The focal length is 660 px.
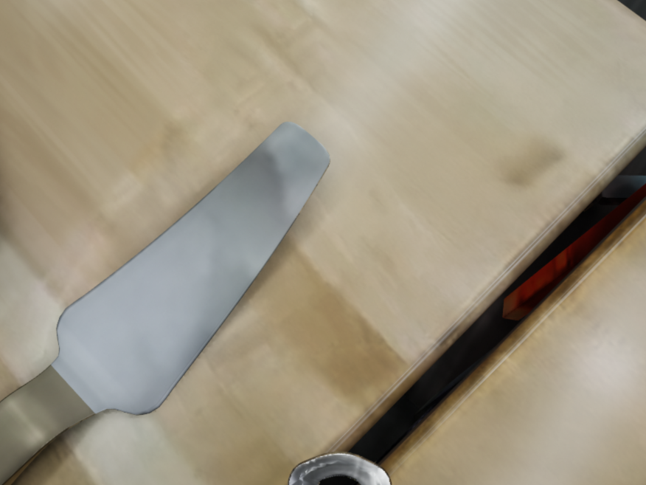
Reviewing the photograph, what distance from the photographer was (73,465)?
0.742 feet

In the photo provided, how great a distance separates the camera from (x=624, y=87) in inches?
10.64

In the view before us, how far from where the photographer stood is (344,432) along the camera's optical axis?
8.98 inches

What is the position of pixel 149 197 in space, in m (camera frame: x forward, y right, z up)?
(0.258, -0.068, 0.018)

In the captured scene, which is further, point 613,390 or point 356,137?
point 356,137

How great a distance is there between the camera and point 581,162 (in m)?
0.260

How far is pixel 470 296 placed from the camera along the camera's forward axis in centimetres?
24.3

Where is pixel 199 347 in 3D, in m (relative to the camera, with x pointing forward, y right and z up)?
(0.236, -0.044, -0.037)

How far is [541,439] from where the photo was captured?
0.226 metres

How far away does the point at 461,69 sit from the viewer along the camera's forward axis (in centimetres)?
27.5

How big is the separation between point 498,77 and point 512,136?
2.8 centimetres

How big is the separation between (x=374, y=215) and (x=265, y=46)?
0.090 m

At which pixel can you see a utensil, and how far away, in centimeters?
(244, 226), 24.3 centimeters

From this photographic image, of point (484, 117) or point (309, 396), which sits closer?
point (309, 396)

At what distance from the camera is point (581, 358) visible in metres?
0.235

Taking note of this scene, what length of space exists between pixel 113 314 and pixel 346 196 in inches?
3.84

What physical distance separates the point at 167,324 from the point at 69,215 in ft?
0.199

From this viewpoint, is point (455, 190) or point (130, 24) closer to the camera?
point (455, 190)
